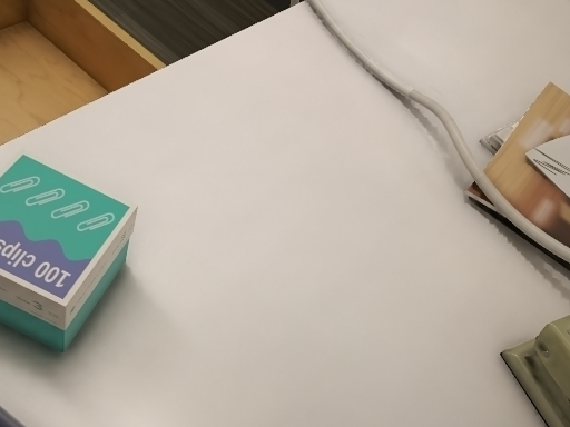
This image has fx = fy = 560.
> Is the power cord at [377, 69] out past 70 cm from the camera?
nope
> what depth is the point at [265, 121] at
46.4 cm
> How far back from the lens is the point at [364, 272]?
40.1 cm
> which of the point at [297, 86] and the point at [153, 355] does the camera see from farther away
the point at [297, 86]
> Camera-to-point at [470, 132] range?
54.6 cm
